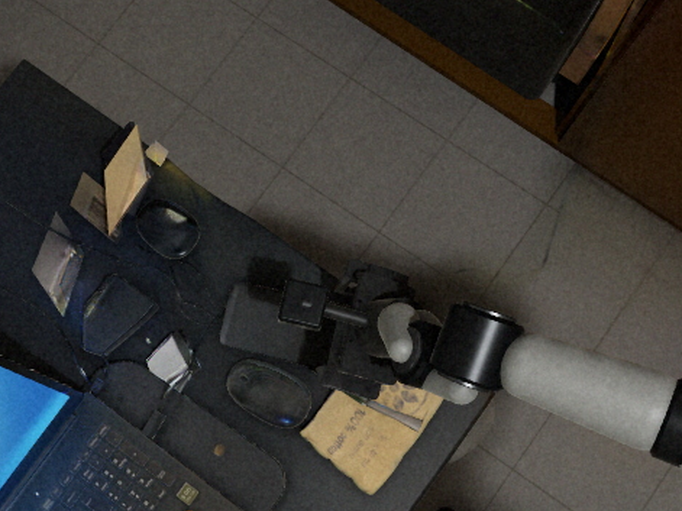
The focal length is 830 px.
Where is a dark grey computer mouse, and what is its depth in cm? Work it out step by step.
Location: (277, 404)
Edge pixels: (229, 373), (308, 413)
Span in the image = √((308 - 229)² + (413 - 373)²) = 89 px
True span ≈ 10.1 cm
Distance from the camera = focal length × true span / span in the image = 830 × 10.1 / 89 = 94.2 cm
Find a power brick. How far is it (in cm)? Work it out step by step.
Location: (133, 310)
Edge pixels: (89, 352), (137, 289)
Span in the image = √((137 - 89)² + (352 - 289)²) = 79 px
True span ≈ 9.0 cm
Distance from the camera = focal length × true span / span in the image = 830 × 9.0 / 79 = 94.6 cm
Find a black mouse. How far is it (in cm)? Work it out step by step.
Location: (161, 232)
Edge pixels: (142, 207), (192, 247)
Span in the image = √((192 - 142)² + (247 - 207)²) = 64 px
True span ≈ 7.6 cm
Distance from the camera = focal length × true span / span in the image = 830 × 7.6 / 64 = 98.6 cm
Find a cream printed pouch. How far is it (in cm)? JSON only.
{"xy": [380, 442], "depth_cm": 93.1}
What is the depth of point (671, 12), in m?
1.207
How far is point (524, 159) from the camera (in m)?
1.793
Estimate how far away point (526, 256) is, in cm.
176.1
